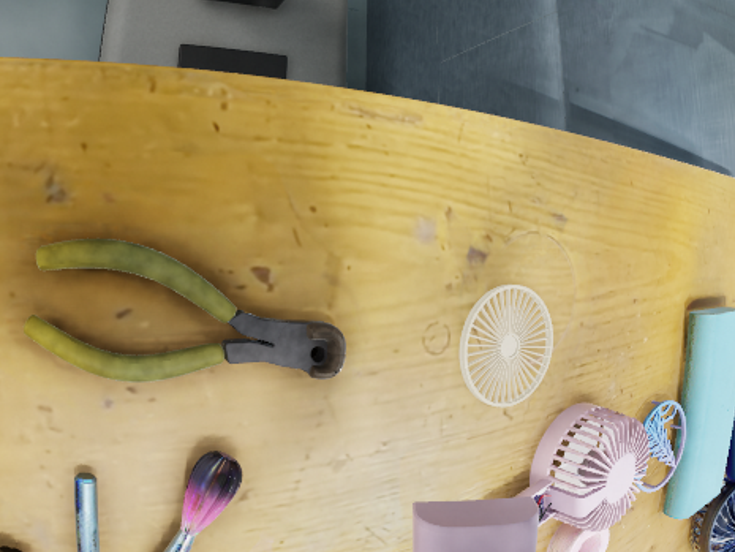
I'm trying to figure out if the spot at pixel column 141, row 71 or the teal case seen at column 710, row 400 is closer to the camera. Which? Answer in a sentence.
Pretty sure it's the spot at pixel column 141, row 71.
What's the distance to the spot at pixel column 685, row 443 from the camera position in millimeters? Answer in a sentence.
That's 327 mm.
Looking at this photo, what's the depth of the pink handheld fan seen at column 606, row 497 in millimeters? Answer in a sentence.
I'd say 239 mm.
Along the camera's depth axis, how much farther is the spot at pixel column 710, row 435 than the green handled nippers seen at column 280, row 351 in millimeters? Tell me briefly.
144 mm.
How far away from the viewer does the brush seen at column 217, row 468 sit in millimeters? Tell me briefly.
Depth: 165 mm.
how far apart the teal case seen at column 710, row 400 and the pink handheld fan seen at column 606, row 497
[millimeters] Tell me briefly.
Straight line: 154 mm.
Please report the distance between the lens and the spot at pixel column 264, row 38. [millimeters] Tell me briefly.
856 mm.
